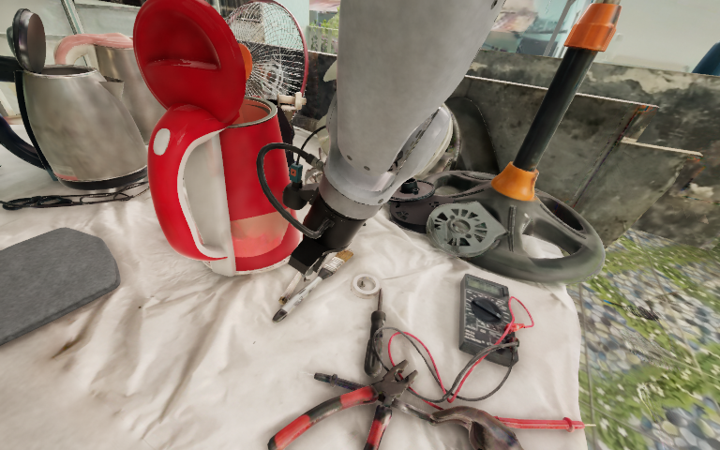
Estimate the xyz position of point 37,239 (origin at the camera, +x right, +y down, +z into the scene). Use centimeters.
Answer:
(-49.7, 2.2, 42.9)

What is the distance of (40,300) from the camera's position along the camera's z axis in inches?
13.71

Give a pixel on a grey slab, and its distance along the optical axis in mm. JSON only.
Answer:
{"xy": [39, 294], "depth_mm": 355}

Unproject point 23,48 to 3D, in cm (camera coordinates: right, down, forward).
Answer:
(-53.8, -28.3, 44.5)

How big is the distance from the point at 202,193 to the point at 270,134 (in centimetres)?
11.0

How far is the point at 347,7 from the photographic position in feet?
0.493

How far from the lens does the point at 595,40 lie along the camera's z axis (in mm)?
436

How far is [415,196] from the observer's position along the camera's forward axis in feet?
2.041

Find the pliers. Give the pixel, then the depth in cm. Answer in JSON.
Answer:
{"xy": [378, 432], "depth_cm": 27.3}

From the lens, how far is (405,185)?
2.092 feet

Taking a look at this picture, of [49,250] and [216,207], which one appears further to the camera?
[49,250]

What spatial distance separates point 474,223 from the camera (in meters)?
0.545

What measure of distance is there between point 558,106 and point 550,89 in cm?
3.3

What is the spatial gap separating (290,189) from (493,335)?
1.071 feet

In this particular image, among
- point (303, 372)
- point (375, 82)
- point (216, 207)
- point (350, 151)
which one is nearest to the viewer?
point (375, 82)

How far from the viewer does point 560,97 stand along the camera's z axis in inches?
19.39

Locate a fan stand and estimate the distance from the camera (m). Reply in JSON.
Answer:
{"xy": [569, 232], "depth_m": 0.582}

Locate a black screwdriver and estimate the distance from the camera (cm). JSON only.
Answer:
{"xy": [370, 366], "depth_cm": 32.5}

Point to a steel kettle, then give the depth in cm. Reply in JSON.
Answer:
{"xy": [91, 120], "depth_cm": 51.5}

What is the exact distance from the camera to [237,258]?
1.343ft

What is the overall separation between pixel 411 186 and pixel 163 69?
0.481 m

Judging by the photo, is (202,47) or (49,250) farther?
(49,250)
